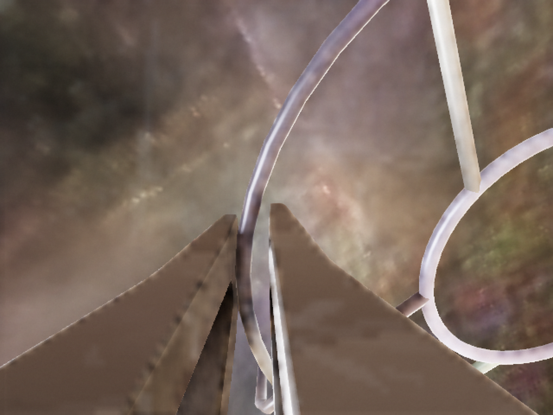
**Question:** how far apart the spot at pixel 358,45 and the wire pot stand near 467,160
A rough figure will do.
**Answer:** ~6 cm.

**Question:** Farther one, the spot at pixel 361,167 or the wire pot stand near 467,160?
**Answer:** The spot at pixel 361,167.

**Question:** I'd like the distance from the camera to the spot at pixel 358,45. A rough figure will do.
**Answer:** ~11 cm.

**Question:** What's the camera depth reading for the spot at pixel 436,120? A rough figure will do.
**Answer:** ~13 cm.

